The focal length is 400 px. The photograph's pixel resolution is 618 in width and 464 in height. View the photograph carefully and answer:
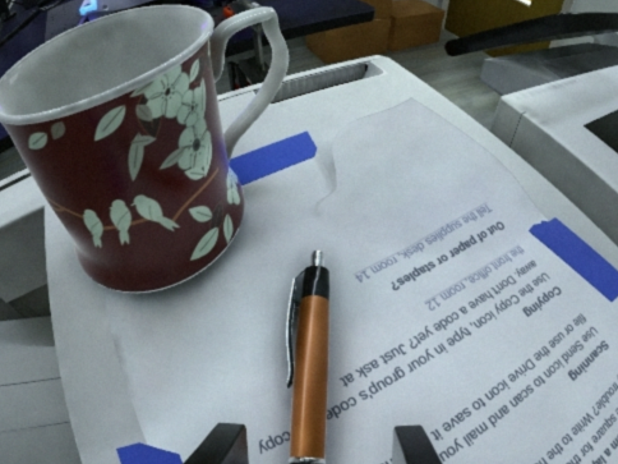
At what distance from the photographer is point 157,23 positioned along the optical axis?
15.8 cm

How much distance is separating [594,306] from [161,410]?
194 mm

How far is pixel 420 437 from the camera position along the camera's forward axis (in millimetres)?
81

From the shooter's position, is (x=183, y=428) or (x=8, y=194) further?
(x=8, y=194)

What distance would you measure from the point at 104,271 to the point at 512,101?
263 mm

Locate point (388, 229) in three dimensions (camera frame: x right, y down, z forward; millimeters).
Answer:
(38, -1, 188)

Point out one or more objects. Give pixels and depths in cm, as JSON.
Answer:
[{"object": "pen", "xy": [314, 331], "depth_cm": 14.2}, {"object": "red cup", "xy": [101, 145], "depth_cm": 11.3}]

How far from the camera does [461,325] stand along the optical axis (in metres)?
0.155

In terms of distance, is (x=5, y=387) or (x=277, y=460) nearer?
(x=277, y=460)

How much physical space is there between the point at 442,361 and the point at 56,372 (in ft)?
0.788

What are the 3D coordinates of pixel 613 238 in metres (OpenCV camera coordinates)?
(0.185, 0.004, 0.197)

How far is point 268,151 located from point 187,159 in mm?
93

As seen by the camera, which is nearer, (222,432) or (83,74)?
(222,432)

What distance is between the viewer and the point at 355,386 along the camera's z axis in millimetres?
142

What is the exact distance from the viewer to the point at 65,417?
20.6 centimetres

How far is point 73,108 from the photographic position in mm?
98

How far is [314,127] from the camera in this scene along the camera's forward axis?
24.3cm

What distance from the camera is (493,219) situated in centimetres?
18.7
